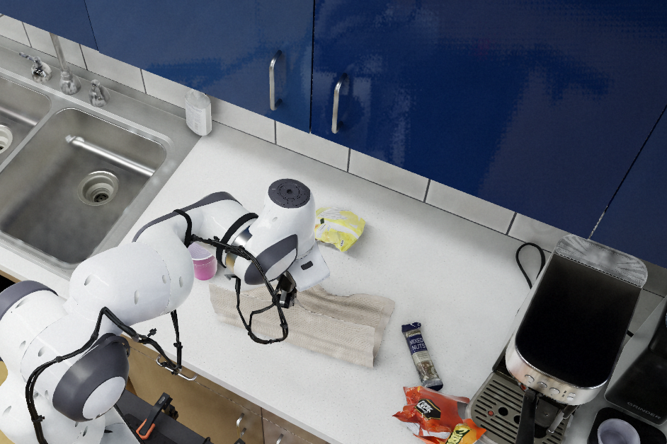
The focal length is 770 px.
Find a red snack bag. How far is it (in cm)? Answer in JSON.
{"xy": [433, 414], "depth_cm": 147.0}
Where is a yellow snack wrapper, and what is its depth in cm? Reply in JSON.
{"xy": [341, 235], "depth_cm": 172.9}
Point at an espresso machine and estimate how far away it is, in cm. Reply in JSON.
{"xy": [576, 365], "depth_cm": 128.3}
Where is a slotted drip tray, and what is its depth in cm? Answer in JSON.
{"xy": [537, 443], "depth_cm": 147.5}
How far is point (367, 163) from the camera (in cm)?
184.7
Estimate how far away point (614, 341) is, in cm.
130.4
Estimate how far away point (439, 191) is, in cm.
178.9
